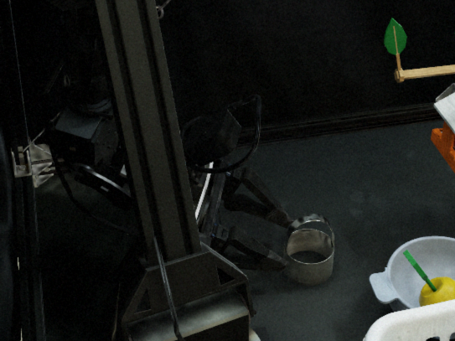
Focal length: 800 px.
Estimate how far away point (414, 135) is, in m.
1.12
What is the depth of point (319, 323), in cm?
83.0
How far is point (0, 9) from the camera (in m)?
0.86
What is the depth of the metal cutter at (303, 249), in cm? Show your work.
True span ~ 5.7 cm
Endpoints: (284, 249), (334, 249)
Span in the image = 334 - 284 = 50 px
Depth = focal length * true span / span in the image = 800 * 5.7 / 50 = 91.2 cm
